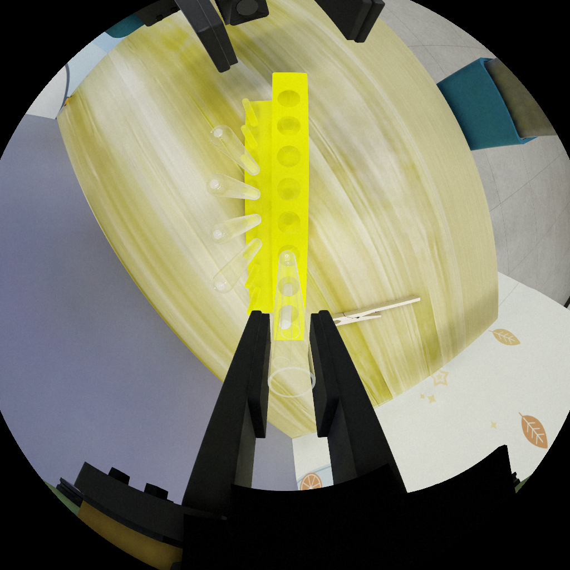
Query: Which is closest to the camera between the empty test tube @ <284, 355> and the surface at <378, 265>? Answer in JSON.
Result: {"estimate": "empty test tube @ <284, 355>"}
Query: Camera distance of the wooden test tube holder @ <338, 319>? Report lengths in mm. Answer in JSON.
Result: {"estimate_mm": 318}
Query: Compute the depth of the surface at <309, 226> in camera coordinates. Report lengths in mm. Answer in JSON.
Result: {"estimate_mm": 281}
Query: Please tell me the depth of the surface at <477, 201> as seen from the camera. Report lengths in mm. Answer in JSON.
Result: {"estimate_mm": 252}
